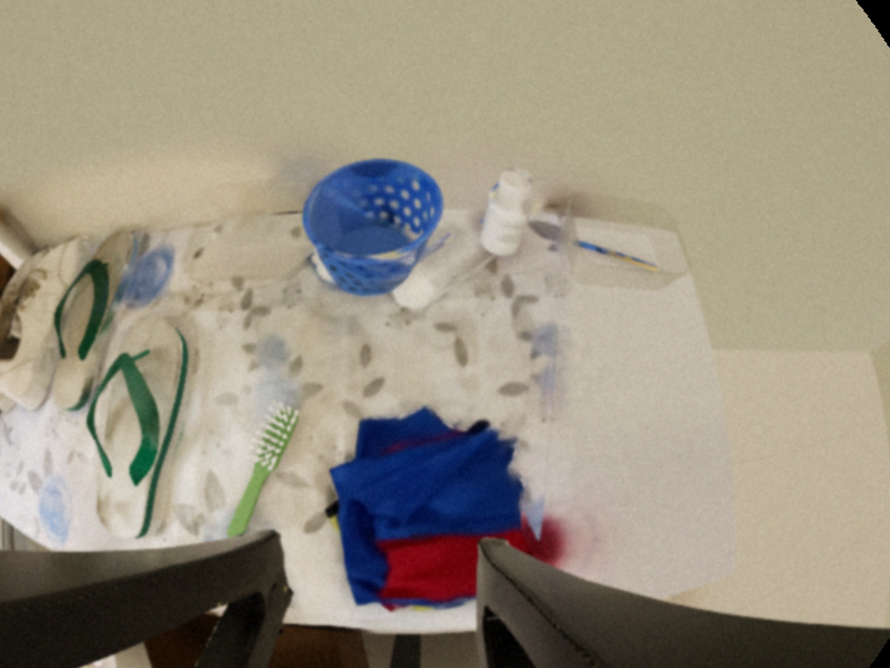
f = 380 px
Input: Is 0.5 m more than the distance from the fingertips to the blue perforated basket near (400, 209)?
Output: yes
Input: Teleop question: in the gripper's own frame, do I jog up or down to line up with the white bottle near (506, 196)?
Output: up
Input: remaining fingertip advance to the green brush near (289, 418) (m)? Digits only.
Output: 0.276
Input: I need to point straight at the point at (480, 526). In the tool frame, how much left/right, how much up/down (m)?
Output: right: 0.057; down: 0.125
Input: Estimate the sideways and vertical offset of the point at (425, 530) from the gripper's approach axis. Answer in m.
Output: right: 0.010; down: 0.123
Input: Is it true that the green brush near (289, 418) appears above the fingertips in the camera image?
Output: yes
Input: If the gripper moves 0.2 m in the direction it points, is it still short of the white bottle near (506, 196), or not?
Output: yes
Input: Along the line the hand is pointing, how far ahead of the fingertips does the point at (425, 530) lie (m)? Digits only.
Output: 0.223
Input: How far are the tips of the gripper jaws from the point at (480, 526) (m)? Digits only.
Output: 0.270
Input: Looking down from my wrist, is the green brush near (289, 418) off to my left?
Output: yes
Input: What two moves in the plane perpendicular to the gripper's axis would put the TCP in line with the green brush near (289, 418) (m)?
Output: left: 0.121; down: 0.040
